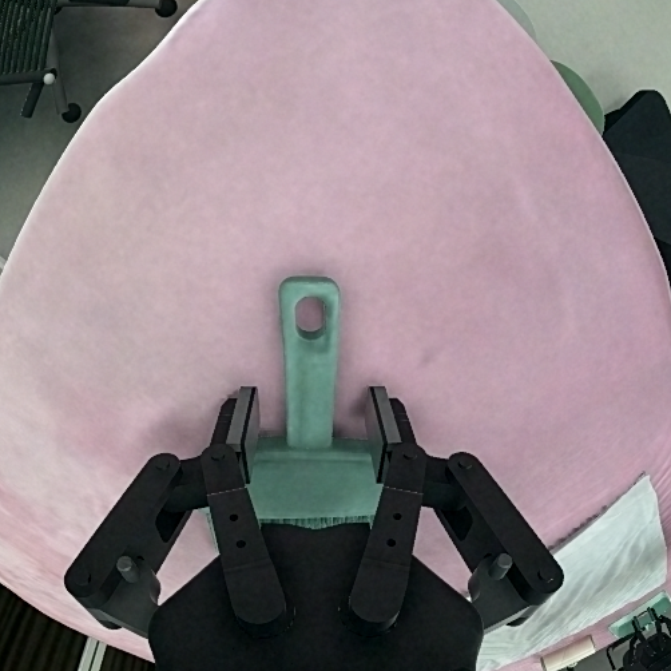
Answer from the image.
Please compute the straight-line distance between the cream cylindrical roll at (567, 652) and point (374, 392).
~803 millimetres
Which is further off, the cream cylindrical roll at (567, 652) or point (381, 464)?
I'd go with the cream cylindrical roll at (567, 652).
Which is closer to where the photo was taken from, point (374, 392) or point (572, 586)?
Point (374, 392), by the look of it.
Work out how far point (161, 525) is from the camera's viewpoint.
116 millimetres, roughly.
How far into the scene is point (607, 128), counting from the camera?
Its depth is about 615 millimetres.
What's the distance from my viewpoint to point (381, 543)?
Point (381, 543) sits about 92 millimetres away.
